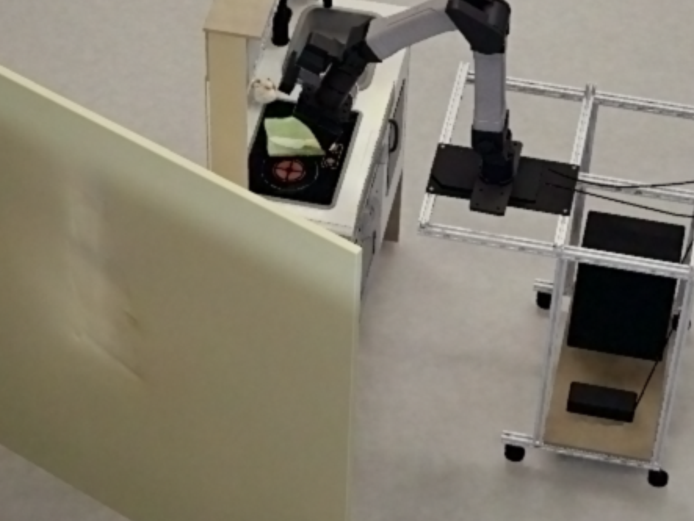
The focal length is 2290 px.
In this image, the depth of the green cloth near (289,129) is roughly 4.45 m.
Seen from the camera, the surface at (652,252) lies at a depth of 4.72 m.
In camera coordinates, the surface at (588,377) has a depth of 4.83 m.
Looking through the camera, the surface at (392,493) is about 4.72 m away.
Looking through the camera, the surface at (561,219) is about 4.33 m away.
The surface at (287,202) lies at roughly 4.33 m from the camera.
